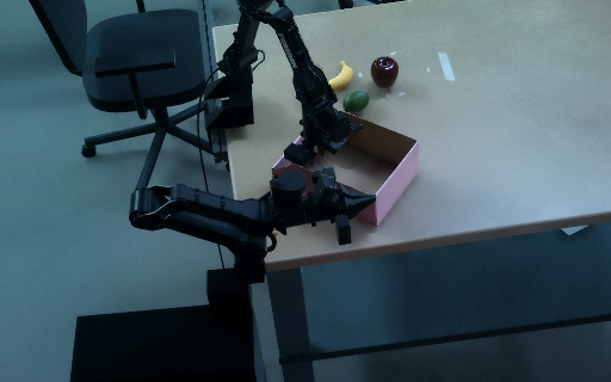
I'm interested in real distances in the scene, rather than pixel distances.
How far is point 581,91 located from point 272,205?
1032mm

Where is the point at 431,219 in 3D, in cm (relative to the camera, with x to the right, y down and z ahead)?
(30.5, 6.8, 253.5)

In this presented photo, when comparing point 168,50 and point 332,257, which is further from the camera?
point 168,50

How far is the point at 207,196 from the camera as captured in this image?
7.236ft

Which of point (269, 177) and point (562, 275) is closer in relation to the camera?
point (269, 177)

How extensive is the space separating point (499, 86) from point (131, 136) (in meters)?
1.701

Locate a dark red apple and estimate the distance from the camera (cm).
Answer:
[388, 74], 279.4 cm

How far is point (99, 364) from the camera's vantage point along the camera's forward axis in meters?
2.360

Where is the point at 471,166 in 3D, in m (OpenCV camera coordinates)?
(0.420, -0.062, 2.641)

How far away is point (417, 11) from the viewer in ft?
10.068

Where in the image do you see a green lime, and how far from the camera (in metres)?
[358, 98], 2.760 metres

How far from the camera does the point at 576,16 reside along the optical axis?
9.847 ft

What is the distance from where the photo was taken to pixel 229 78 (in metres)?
2.711

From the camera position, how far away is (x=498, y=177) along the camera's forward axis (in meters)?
2.610

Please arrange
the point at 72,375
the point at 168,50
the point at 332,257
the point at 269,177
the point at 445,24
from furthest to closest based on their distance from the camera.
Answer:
1. the point at 168,50
2. the point at 445,24
3. the point at 269,177
4. the point at 332,257
5. the point at 72,375

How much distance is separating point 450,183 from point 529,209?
0.675 feet

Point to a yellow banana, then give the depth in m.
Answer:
(340, 80), 2.843 m

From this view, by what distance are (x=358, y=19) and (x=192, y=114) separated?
1.200 meters

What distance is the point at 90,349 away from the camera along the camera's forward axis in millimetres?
2390

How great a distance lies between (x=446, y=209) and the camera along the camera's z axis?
100.46 inches
